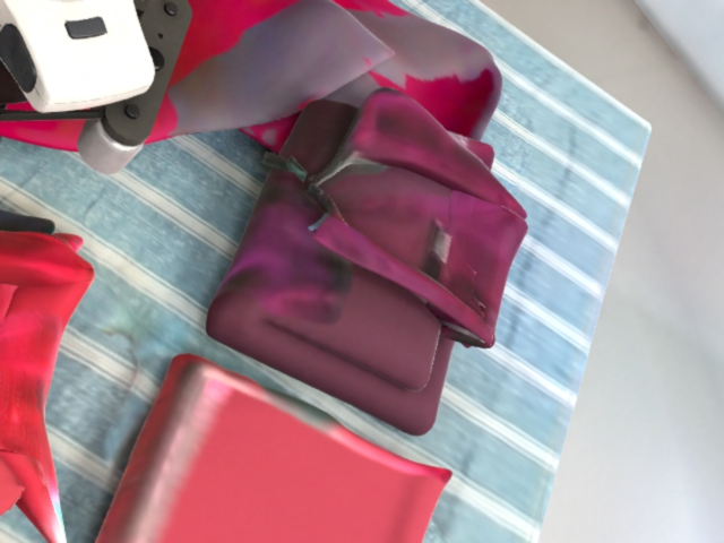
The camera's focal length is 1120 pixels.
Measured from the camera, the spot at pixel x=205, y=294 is 88.3 centimetres away.
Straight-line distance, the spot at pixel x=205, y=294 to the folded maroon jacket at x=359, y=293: 12.5 centimetres.
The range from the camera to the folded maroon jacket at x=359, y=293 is 85.1 centimetres.
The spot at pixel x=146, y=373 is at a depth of 82.1 centimetres.
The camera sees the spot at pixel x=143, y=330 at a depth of 83.9 centimetres.
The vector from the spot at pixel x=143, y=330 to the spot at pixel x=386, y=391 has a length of 19.1 centimetres.
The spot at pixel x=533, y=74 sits 126.8 centimetres from the camera.
